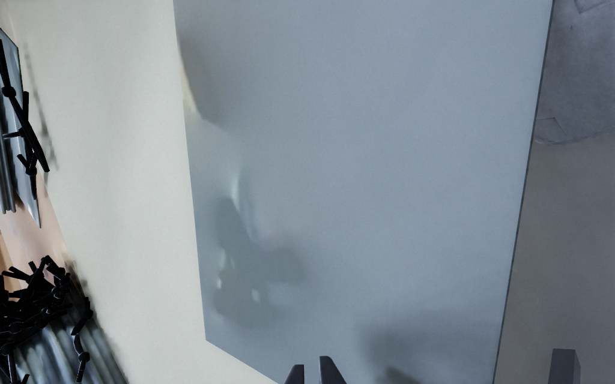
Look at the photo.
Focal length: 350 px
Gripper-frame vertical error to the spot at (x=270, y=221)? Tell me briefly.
Go 32 millimeters up.
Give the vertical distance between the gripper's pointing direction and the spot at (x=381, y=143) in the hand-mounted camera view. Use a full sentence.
The gripper's vertical error to the spot at (x=381, y=143), expressed in its own frame, is 67 millimeters up.
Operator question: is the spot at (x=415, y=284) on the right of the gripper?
yep
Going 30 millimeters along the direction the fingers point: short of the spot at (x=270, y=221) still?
yep
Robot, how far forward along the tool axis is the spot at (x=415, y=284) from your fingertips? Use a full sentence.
The forward distance from the fingertips along the gripper's axis to the spot at (x=415, y=284) is 9 millimeters.
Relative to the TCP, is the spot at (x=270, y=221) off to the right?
nope
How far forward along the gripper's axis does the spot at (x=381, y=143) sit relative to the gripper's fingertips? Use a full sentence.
The approach-axis offset between the TCP and the spot at (x=381, y=143) is 17 millimeters.
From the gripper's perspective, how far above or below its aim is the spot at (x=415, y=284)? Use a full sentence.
In the tool frame, the up-or-down offset from the tool line to the spot at (x=415, y=284) is 26 millimeters up.
